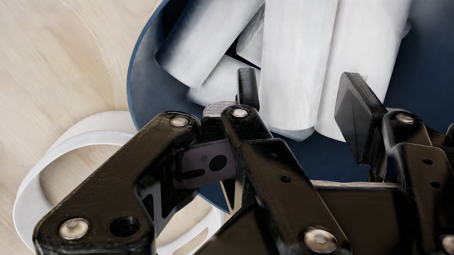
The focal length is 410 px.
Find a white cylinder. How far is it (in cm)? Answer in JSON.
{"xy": [185, 56], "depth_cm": 20.3}
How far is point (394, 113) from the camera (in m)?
0.13
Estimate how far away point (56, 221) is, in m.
0.08
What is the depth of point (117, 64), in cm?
25.9
